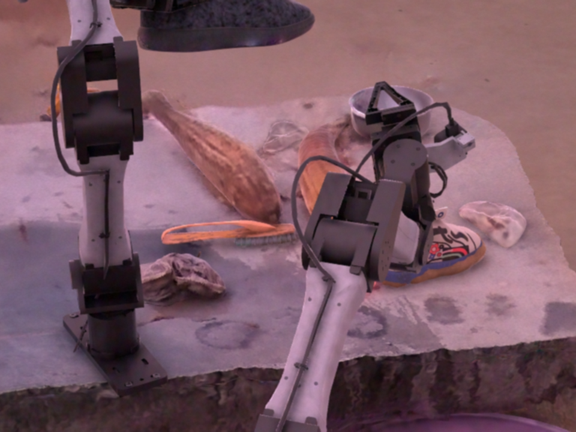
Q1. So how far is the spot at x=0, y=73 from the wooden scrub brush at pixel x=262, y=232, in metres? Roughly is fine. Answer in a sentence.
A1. A straight line from the spot at x=0, y=73 to the wooden scrub brush at pixel x=262, y=232 would be 1.6 metres long.

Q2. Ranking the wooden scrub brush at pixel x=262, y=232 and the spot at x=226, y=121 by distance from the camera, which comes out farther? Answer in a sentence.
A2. Seen from the camera, of the wooden scrub brush at pixel x=262, y=232 and the spot at x=226, y=121 the further one is the spot at x=226, y=121.

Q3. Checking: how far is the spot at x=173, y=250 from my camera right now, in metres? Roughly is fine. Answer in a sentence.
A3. The spot at x=173, y=250 is at a depth of 2.3 metres.

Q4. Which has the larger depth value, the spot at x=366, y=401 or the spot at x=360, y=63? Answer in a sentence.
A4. Of the spot at x=366, y=401 and the spot at x=360, y=63, the camera is farther from the spot at x=360, y=63.

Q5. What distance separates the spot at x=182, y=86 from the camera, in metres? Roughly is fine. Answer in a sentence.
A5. The image puts the spot at x=182, y=86 at a depth of 3.7 metres.

